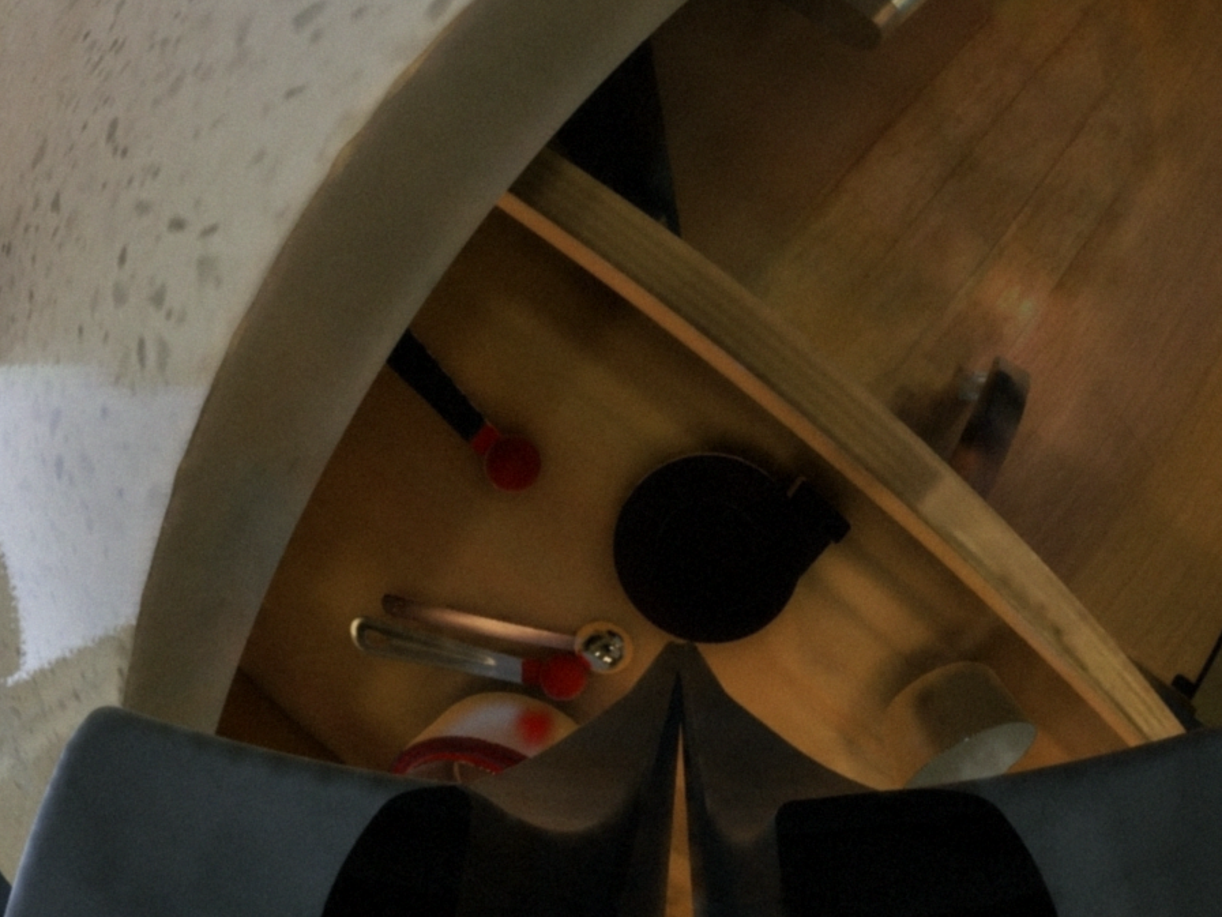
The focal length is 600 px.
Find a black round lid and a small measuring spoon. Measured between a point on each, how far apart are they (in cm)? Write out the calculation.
Black round lid: pixel (732, 547), depth ≈ 19.4 cm
Small measuring spoon: pixel (609, 649), depth ≈ 20.5 cm
Offset in the image plane ≈ 5.6 cm
Depth offset = 20.5 - 19.4 = 1.1 cm
Distance = √(offset in the image plane² + depth offset²) = √(5.6² + 1.1²) = 5.7 cm
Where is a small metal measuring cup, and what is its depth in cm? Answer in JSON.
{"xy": [927, 747], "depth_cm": 17.0}
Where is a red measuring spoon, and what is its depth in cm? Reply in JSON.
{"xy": [566, 681], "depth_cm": 20.4}
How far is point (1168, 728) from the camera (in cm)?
12.3
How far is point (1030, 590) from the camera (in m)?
0.116
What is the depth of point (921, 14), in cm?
28.4
